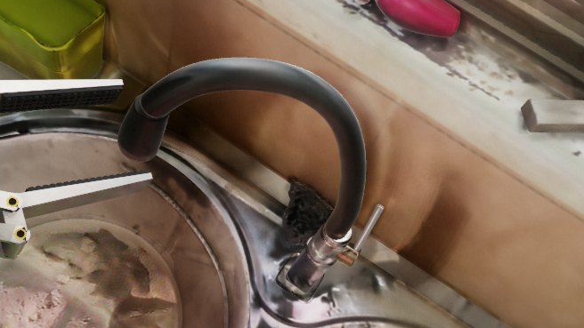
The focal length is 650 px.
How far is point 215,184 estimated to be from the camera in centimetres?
73.1

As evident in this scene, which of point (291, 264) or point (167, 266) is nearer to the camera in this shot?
point (291, 264)

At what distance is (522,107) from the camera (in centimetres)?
52.7

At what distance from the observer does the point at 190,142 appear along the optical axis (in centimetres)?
75.0

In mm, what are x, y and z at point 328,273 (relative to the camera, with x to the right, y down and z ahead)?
(39, 120, 709)

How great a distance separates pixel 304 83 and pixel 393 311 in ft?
1.294

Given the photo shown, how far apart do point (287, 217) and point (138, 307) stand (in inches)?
8.12

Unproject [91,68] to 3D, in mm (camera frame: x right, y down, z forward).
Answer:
(-229, -109, 739)

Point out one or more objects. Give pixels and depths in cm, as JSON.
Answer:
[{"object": "silver tap lever", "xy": [358, 245], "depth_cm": 59.9}, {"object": "pink bottle", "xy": [437, 17], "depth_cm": 52.5}, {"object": "grey block", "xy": [533, 116], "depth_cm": 51.3}, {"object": "gooseneck tap", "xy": [305, 263], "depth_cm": 63.6}]

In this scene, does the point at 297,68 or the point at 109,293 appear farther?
the point at 109,293

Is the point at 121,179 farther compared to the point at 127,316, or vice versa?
the point at 127,316

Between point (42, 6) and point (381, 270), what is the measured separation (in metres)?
0.470

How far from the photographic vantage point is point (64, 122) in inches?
28.53

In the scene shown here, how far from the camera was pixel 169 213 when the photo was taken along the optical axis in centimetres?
72.7

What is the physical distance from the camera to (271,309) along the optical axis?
676 millimetres

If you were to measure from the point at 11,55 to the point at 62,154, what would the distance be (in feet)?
0.436

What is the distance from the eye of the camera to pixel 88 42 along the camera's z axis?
695 millimetres

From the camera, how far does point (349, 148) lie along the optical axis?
447 millimetres
